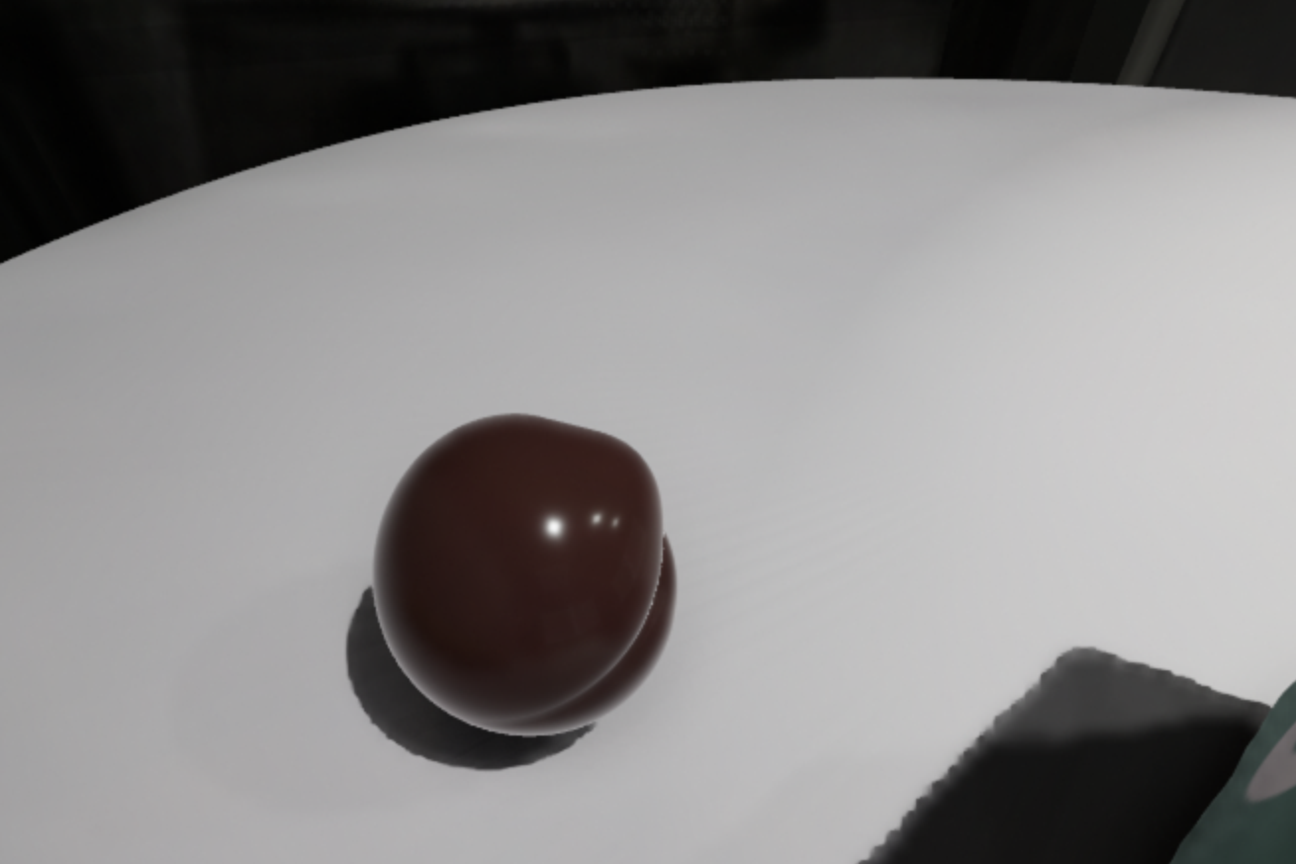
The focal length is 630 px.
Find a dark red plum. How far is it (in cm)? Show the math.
Position in the image: (580, 596)
Endpoints: (525, 413), (525, 735)
Span in pixels = 735 - 413 = 322 px
True span ≈ 4.7 cm
Depth = focal length * true span / span in pixels = 630 * 4.7 / 322 = 9.2 cm
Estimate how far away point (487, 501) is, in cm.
8.8
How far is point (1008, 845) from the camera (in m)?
0.097
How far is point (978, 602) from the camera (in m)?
0.132
